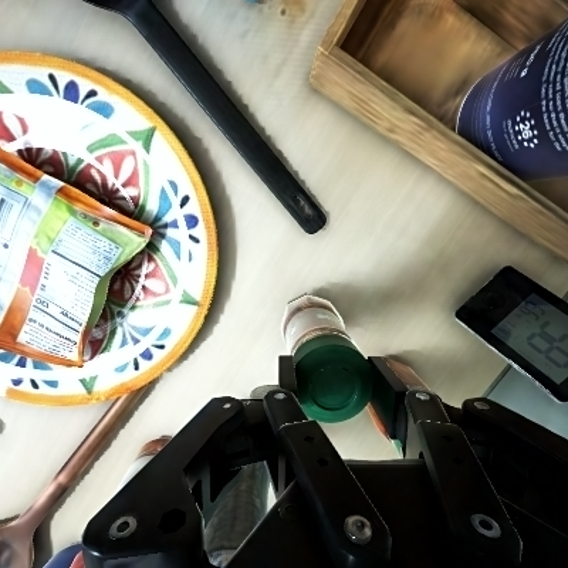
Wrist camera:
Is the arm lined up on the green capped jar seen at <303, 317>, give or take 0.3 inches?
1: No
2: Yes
1
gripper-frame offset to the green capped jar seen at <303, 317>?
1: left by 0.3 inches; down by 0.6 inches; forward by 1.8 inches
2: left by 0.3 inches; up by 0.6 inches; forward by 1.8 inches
2
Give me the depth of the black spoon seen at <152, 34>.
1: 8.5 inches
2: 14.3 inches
1
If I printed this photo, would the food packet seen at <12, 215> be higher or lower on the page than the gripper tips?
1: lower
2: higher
2
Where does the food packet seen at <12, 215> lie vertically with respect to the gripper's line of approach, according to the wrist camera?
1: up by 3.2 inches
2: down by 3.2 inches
1
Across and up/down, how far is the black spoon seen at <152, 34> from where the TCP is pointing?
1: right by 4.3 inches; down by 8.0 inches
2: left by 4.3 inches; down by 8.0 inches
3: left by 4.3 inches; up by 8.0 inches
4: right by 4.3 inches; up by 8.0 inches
3
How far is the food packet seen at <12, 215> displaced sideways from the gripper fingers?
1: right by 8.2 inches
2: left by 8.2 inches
2
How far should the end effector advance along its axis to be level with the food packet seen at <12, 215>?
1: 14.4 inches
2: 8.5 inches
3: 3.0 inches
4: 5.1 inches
3
